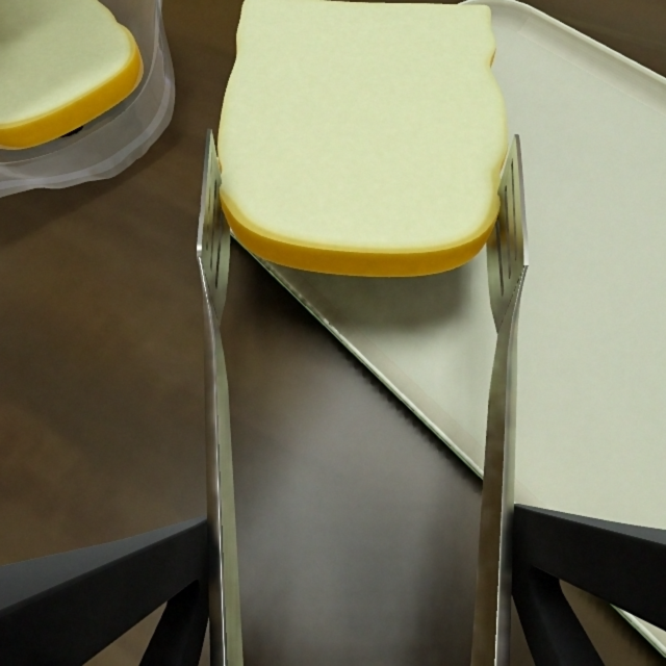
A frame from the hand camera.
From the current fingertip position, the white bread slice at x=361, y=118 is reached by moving 0.5cm to the right, 11.1cm up and 10.3cm forward.
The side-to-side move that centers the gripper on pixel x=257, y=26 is 3.8cm to the left.
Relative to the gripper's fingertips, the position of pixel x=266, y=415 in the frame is higher.
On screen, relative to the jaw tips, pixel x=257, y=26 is higher.
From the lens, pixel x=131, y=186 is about 26.2cm away.
